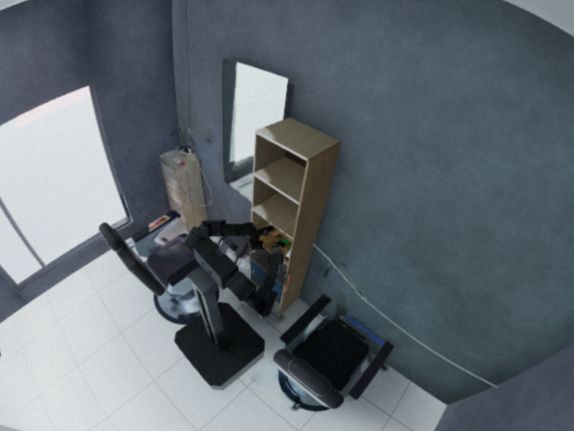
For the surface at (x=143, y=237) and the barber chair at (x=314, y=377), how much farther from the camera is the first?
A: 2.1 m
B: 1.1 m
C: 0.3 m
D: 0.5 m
B
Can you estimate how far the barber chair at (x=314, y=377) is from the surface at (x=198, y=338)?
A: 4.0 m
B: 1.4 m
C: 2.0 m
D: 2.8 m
B
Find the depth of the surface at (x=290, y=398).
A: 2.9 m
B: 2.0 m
B
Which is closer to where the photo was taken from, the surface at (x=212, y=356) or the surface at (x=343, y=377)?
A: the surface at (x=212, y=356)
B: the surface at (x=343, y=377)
B
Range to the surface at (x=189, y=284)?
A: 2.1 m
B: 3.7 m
A
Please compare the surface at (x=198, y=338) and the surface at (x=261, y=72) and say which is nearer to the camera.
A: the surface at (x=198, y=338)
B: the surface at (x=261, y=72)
B
